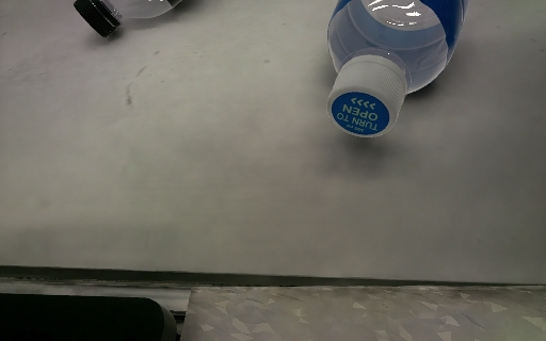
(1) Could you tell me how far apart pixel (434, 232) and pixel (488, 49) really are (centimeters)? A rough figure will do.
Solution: 13 cm
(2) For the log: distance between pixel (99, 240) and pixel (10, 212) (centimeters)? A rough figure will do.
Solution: 7 cm
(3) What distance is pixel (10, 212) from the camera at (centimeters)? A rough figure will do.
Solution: 19 cm
